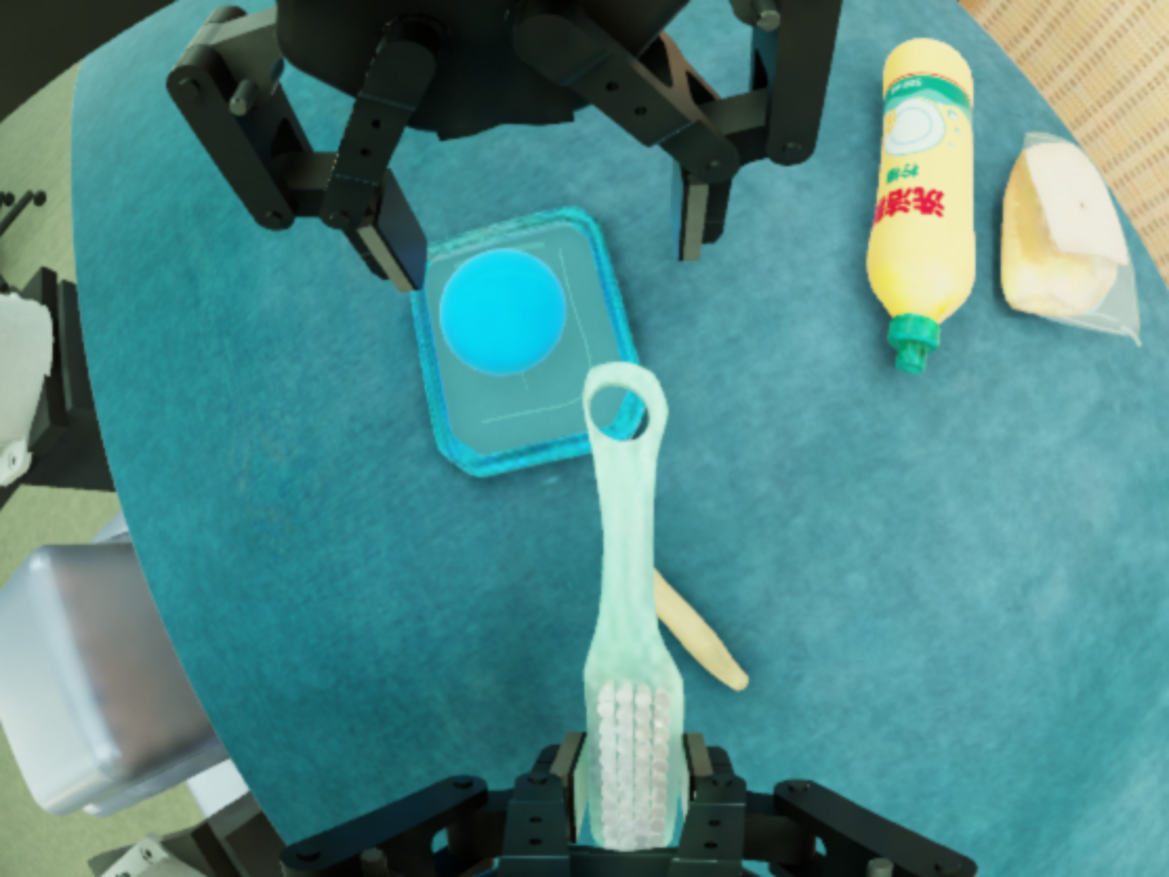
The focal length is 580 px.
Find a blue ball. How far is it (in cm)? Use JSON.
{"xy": [520, 291], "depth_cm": 24.2}
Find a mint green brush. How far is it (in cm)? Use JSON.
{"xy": [625, 741], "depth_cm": 15.6}
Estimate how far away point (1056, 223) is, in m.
0.279
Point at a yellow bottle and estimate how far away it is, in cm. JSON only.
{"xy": [938, 78], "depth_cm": 26.1}
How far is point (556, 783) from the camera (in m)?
0.129
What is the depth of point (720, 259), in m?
0.311
